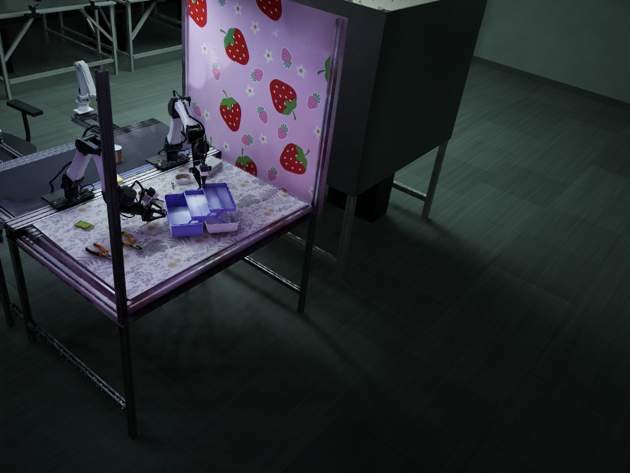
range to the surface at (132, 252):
2.53 m
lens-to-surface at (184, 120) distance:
2.79 m
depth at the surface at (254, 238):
2.75 m
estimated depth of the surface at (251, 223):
2.83 m
